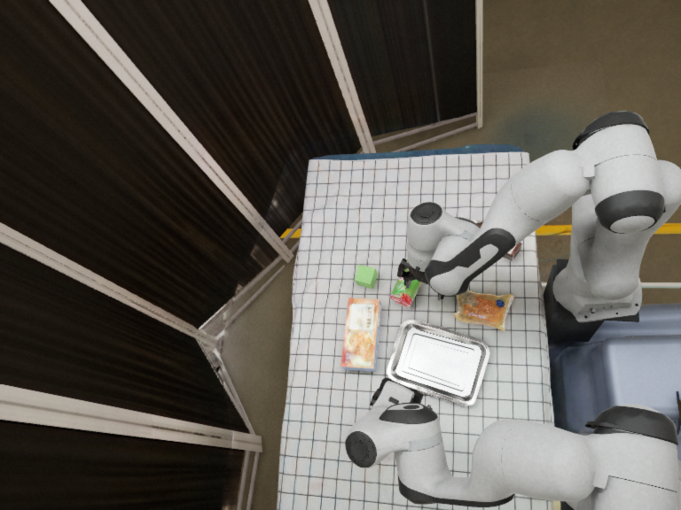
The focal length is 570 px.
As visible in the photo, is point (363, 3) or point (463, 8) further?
point (463, 8)

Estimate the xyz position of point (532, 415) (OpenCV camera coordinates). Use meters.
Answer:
(0.501, 0.420, 1.491)

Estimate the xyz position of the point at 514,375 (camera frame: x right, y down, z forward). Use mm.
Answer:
(468, 325, 1537)

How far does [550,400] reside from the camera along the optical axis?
1.523 metres

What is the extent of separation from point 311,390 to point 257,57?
101.5 centimetres

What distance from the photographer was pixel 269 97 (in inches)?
74.54

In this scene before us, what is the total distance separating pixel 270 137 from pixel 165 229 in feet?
1.604

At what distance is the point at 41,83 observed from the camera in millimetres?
1283

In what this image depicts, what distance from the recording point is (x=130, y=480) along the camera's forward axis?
1.488 meters

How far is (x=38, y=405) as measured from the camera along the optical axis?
117.1 centimetres

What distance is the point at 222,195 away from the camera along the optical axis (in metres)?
1.993

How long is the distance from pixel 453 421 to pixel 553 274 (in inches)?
19.65

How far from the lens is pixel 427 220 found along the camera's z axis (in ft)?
4.101

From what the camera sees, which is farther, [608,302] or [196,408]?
[196,408]

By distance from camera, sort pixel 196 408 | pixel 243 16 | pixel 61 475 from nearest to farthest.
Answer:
pixel 61 475
pixel 243 16
pixel 196 408

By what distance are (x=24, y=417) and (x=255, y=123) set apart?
3.765ft

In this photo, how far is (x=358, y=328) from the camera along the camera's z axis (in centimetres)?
162.8
